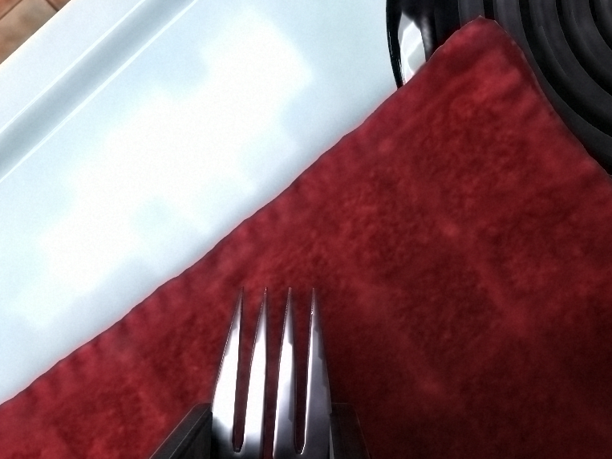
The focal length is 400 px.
(1) the depth at the spot at pixel <289, 298> in meters? No need to be exact.
Solution: approx. 0.09m
(2) Is the spot at pixel <452, 153> less than 0.2m out from the lens? (Y/N)
Solution: Y
(3) Along the viewing direction, how far away is the spot at pixel <83, 103> in meters? No need to be exact.
Solution: approx. 0.14m
(4) Of the spot at pixel <593, 14> and the spot at pixel <243, 457>, which has the smaller depth?
Solution: the spot at pixel <243, 457>
(5) how far apart the spot at pixel <243, 457> and the spot at pixel <593, 14>
(in meters) No need to be exact.
Solution: approx. 0.17m
